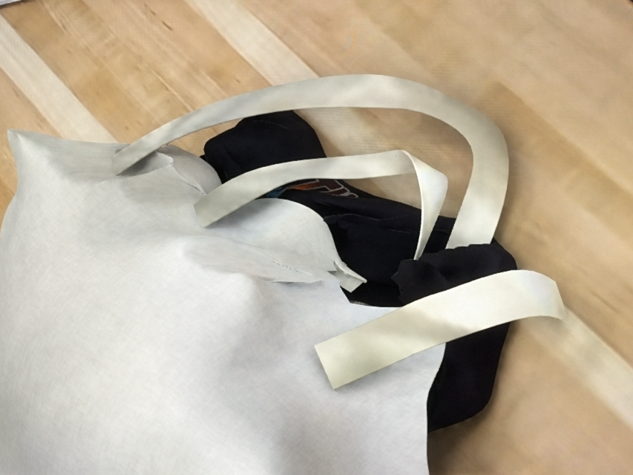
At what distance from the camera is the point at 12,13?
1340 millimetres

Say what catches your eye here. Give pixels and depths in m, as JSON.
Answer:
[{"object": "cream tote bag", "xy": [255, 379], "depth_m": 0.979}]

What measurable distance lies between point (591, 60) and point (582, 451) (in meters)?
0.266

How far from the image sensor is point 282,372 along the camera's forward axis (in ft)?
3.257

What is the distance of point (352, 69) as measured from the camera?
1.206 meters

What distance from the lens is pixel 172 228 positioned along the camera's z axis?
1.069 meters

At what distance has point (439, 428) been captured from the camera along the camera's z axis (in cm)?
102.9

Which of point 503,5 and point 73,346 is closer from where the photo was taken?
point 73,346

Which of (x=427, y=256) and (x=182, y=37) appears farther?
(x=182, y=37)

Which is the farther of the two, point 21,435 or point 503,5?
point 503,5

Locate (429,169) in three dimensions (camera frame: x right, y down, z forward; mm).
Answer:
(70, -42, 1098)

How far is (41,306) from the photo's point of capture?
1.035m

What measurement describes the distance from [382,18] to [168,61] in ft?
0.527

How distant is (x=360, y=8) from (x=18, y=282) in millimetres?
325

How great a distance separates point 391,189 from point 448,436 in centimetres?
17.8

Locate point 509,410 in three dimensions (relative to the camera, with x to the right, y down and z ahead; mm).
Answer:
(115, 103, 1055)

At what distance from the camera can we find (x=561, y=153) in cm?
112.1

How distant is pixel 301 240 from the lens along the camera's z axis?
109.3 centimetres
